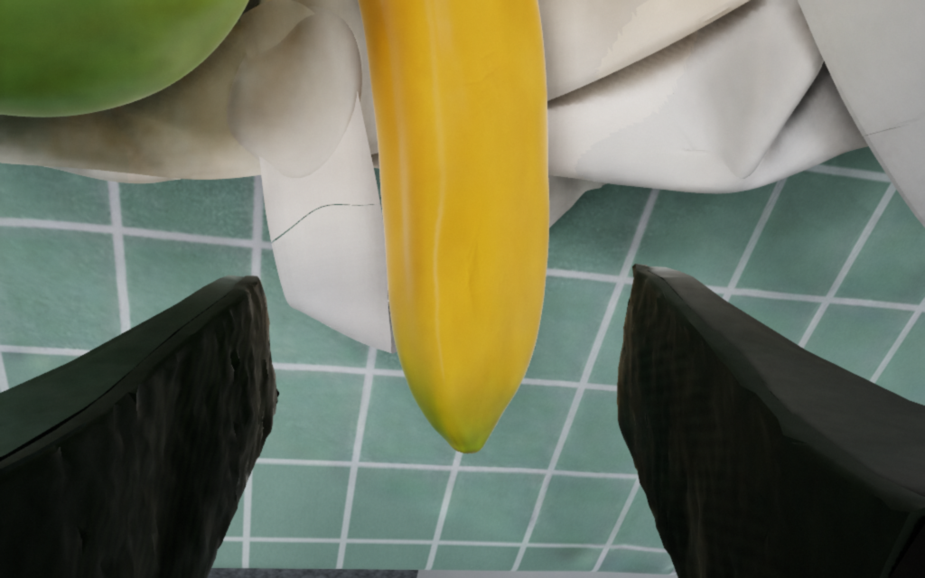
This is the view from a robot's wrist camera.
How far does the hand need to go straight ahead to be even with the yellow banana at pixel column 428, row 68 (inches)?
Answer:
around 1.3 in
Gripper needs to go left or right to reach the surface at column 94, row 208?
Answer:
left
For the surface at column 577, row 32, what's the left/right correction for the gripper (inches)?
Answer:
right: 1.1 in
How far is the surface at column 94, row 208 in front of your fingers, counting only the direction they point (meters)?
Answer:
around 0.088 m
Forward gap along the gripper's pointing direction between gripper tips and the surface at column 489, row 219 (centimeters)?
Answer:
around 2.5 cm
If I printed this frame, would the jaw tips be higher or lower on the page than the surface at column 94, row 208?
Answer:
lower
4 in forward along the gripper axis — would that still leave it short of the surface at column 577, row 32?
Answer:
no
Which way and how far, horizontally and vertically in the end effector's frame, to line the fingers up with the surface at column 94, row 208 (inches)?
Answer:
left: 3.9 in, then down: 0.6 in
